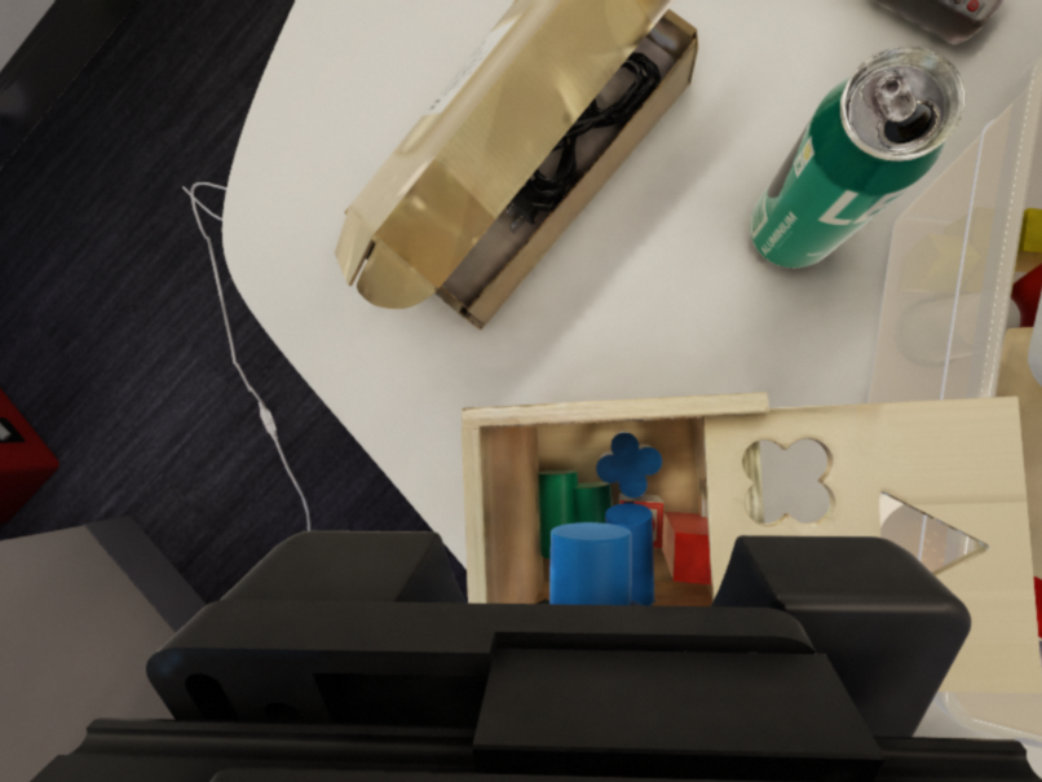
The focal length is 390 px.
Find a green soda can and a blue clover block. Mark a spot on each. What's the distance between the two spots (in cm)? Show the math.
Green soda can: pixel (857, 158), depth ≈ 19.1 cm
Blue clover block: pixel (625, 449), depth ≈ 26.0 cm
Gap in the image plane ≈ 18.1 cm
Depth gap = 26.0 - 19.1 = 6.9 cm
Total distance = √(gap in the image plane² + depth gap²) = √(18.1² + 6.9²) = 19.4 cm
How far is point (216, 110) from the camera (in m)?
1.208
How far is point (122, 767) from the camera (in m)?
0.032
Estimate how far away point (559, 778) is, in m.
0.025
